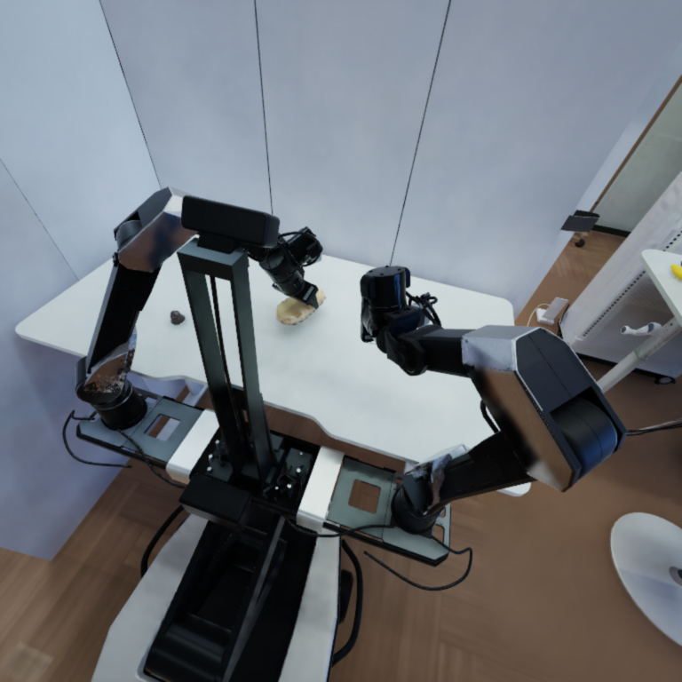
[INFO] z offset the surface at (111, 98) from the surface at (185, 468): 19 centimeters.
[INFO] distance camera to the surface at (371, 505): 127 centimeters.
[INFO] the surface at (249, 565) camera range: 87 centimeters.
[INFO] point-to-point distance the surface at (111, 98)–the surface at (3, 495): 109 centimeters.
